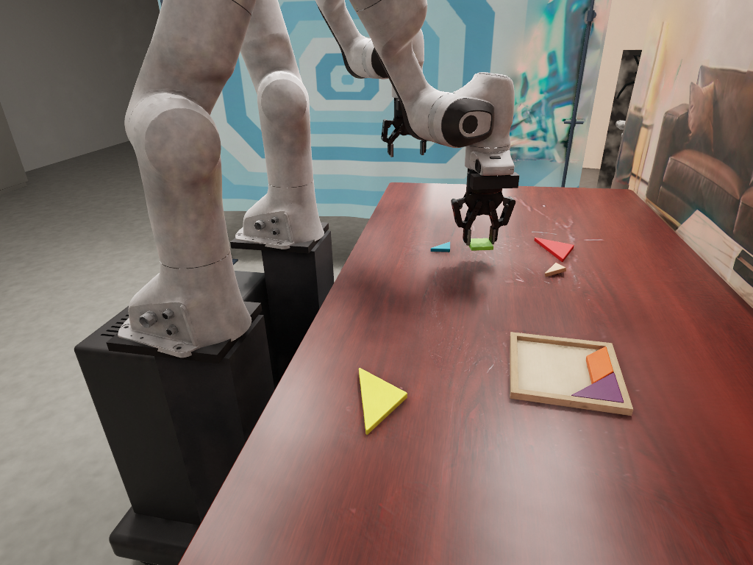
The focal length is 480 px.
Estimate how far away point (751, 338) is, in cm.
80.8
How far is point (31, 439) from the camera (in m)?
1.641
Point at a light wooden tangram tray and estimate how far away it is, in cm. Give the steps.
Position in the image: (545, 368)
Edge pixels: (509, 366), (623, 379)
Span in the image = √((623 - 509)² + (379 - 366)²) = 115 px
Real span ≈ 16.1 cm
Distance = focal length × real span / span in the image = 480 × 16.1 / 115 = 67.2 cm
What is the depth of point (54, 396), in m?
1.840
